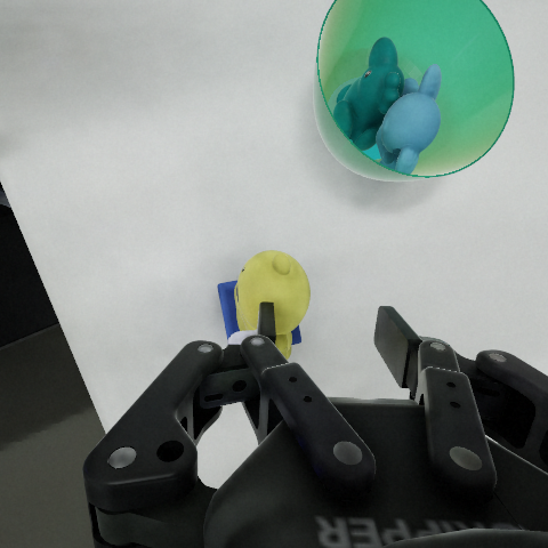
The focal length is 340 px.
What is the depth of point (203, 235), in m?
0.296
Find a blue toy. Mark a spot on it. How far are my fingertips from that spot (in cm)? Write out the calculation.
Where the fingertips would meet: at (323, 317), depth ≈ 17.3 cm
Blue toy: at (420, 126), depth ≈ 23.4 cm
Forward = object depth - fingertip depth = 23.4 - 17.3 = 6.1 cm
Right of the fingertips ≈ 7.8 cm
Down from the fingertips ≈ -12.4 cm
Distance = sqrt(forward^2 + right^2 + down^2) = sqrt(6.1^2 + 7.8^2 + (-12.4)^2) = 15.9 cm
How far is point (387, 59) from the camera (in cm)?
24.9
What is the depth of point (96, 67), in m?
0.288
